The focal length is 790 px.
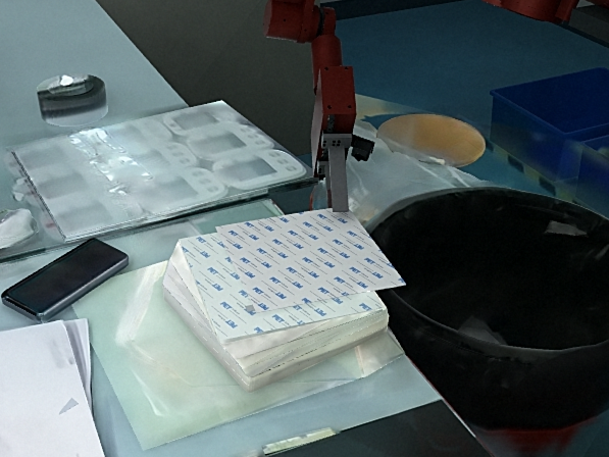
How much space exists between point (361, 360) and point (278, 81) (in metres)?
1.948

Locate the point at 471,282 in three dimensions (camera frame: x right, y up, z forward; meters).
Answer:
(0.352, -0.114, 1.680)

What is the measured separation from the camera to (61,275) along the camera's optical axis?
992mm

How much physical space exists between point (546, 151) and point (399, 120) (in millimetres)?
966

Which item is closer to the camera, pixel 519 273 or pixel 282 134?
pixel 519 273

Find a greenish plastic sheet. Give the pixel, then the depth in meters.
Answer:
(150, 341), 0.916 meters

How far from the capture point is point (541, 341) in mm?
1671

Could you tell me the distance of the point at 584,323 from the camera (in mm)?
1550

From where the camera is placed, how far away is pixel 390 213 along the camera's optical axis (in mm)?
1517

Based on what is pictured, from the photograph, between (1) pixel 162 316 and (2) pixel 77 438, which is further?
(1) pixel 162 316

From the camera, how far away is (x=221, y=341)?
825mm

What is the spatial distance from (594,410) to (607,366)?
0.100m

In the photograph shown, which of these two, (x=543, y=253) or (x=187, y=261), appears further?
(x=543, y=253)

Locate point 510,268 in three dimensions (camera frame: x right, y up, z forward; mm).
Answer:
(424, -84, 1651)

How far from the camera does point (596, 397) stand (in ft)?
4.114

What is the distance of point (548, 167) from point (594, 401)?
1.684 metres

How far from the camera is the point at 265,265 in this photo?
3.063 ft

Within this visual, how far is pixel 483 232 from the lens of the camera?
162.4cm
